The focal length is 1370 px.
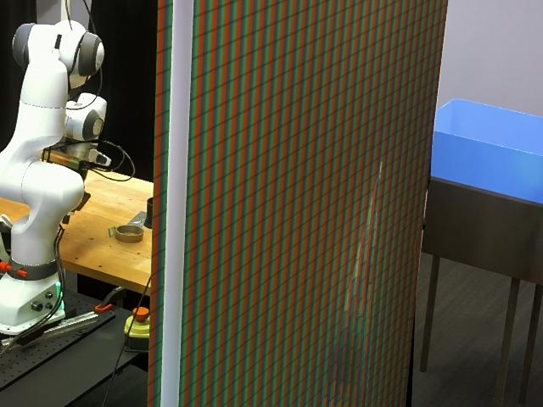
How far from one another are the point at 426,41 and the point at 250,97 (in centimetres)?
79.3

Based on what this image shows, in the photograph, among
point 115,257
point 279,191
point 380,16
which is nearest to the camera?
point 279,191

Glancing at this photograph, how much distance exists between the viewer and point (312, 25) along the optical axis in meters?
2.57

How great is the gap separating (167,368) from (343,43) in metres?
0.79

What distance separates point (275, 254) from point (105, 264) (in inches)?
46.02

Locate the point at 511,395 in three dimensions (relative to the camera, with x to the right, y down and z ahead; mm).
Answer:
(855, 685, 4901)

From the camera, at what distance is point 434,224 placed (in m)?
4.42

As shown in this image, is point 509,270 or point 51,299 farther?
point 509,270

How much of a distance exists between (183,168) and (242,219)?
1.298 feet

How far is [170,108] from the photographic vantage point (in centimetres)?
210.0

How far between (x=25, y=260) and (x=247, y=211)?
3.184 feet

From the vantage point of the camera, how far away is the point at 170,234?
217.9cm

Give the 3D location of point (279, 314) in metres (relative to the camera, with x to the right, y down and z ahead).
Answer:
(0.016, 0.222, 2.762)

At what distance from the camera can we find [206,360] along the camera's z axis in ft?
8.30

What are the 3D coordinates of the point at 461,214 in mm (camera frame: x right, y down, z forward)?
(604, 36, 4358)

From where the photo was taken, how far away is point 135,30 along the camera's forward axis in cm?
442.7

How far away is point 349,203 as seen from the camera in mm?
2934

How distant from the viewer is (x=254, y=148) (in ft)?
8.16

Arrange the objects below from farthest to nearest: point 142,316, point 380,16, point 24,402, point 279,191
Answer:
point 142,316, point 24,402, point 380,16, point 279,191

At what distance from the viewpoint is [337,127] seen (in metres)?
2.78

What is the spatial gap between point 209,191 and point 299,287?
1.660ft

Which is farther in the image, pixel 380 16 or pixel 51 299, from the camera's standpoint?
pixel 51 299

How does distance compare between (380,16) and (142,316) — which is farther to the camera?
(142,316)
